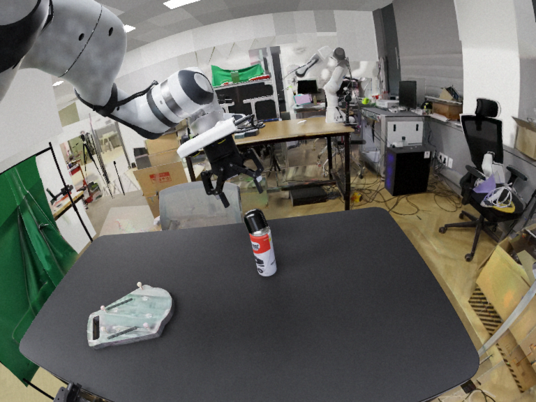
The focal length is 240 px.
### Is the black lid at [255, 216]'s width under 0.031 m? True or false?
False.

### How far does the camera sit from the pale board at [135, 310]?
0.517 m.

